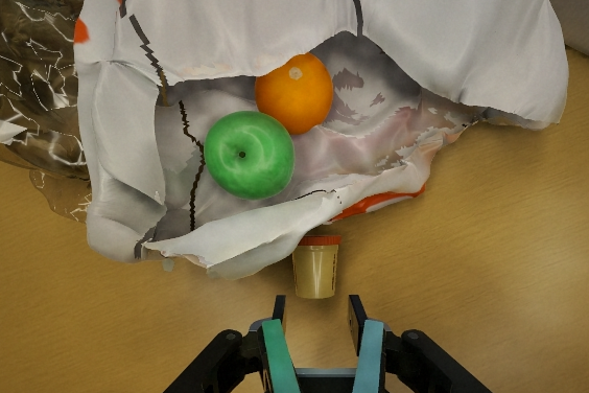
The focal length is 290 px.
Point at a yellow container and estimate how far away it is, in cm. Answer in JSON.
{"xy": [313, 260], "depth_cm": 25.1}
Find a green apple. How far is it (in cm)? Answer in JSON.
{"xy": [264, 155], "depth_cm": 22.9}
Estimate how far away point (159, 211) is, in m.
0.226
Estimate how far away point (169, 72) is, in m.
0.182
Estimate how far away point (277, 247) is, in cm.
21.1
